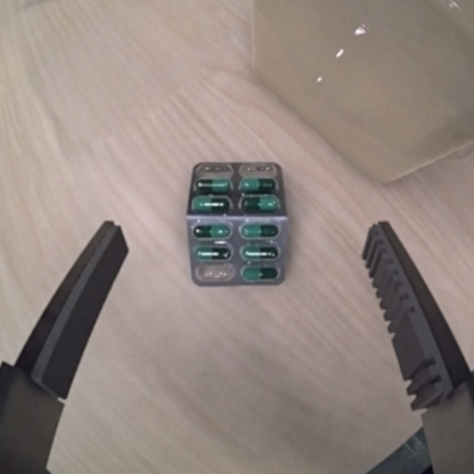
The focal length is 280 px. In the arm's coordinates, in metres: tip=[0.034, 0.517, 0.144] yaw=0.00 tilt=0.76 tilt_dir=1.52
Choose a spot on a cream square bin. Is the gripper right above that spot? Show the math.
Cream square bin: at (377, 1)
Going straight down, the gripper lands at: (243, 248)
Gap right in the picture ≈ 0.041 m
Gap up in the picture ≈ 0.071 m
Picture right, in the arm's axes = (cos(yaw), sin(yaw)) = (cos(0.00), sin(0.00)) = (1.000, 0.000)
Picture up, in the arm's axes = (-sin(yaw), cos(yaw)) = (0.000, 1.000)
Move = gap right · picture right + gap up · picture up = 0.041 · (1.000, 0.000) + 0.071 · (0.000, 1.000) = (0.041, 0.071) m
Target = tip + move = (0.034, 0.517) + (0.041, 0.071) = (0.075, 0.588) m
Length of the move = √(0.041² + 0.071²) = 0.082 m
Lined up (within 0.02 m)? 0.082 ≥ 0.02, so no
